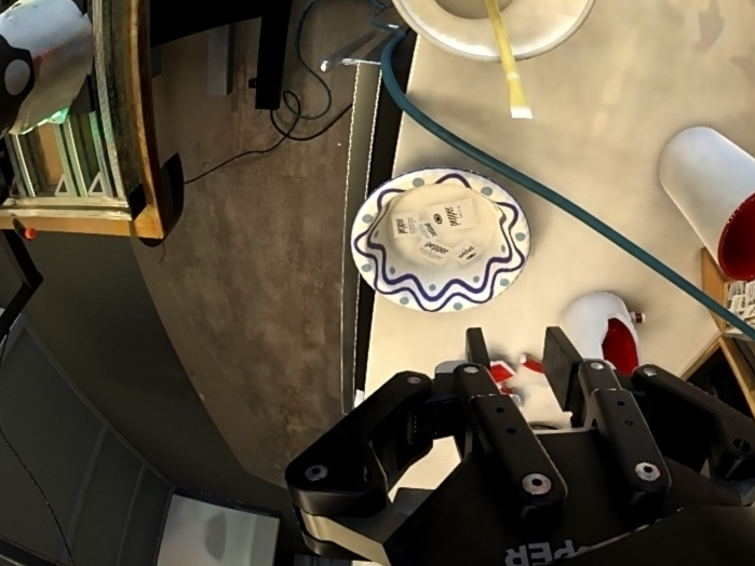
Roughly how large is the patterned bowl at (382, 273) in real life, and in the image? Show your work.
Real size ≈ 14.6 cm
Opposite edges: (351, 239), (530, 239)
Size in the image = 530 − 351 = 179 px
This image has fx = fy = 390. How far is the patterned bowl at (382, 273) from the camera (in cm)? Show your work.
Depth = focal length × real size ÷ size in the image = 390 × 14.6 ÷ 179 = 31.8 cm
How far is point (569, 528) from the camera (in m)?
0.065
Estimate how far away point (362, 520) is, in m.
0.076
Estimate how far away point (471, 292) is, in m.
0.359
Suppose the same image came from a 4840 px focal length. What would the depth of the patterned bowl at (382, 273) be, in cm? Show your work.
Depth = focal length × real size ÷ size in the image = 4840 × 14.6 ÷ 179 = 394.8 cm
